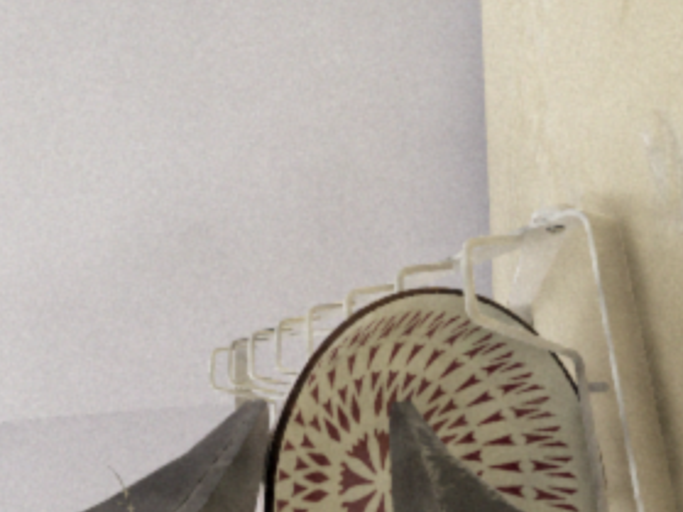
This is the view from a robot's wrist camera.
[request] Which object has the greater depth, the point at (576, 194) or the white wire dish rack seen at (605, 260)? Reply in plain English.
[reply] That's the point at (576, 194).
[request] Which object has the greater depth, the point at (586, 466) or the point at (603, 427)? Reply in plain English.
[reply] That's the point at (603, 427).
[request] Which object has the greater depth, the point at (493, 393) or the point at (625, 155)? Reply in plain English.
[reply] That's the point at (493, 393).
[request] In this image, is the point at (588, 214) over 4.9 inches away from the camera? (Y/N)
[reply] Y
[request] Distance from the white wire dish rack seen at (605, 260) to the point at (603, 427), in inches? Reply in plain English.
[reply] Just about 3.4 inches.
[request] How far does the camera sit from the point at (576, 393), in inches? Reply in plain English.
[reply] 7.3 inches.
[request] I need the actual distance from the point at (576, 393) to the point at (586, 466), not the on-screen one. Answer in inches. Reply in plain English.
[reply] They're about 1.0 inches apart.
